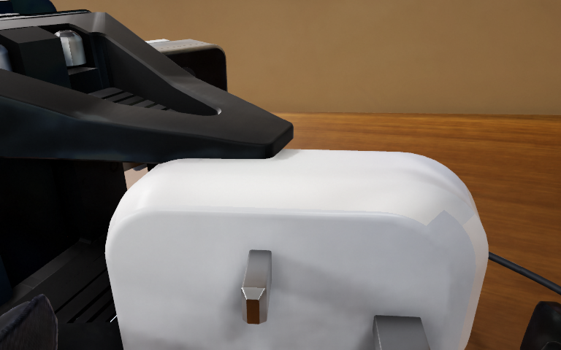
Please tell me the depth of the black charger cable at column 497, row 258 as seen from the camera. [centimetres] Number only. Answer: 22.7
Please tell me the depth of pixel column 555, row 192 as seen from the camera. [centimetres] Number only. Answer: 29.5
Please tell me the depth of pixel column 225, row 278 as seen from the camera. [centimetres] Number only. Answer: 7.4
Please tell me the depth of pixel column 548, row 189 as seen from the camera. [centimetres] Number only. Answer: 29.9
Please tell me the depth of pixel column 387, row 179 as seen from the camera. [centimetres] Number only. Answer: 7.4
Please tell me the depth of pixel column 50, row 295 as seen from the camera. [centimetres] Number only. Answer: 12.5
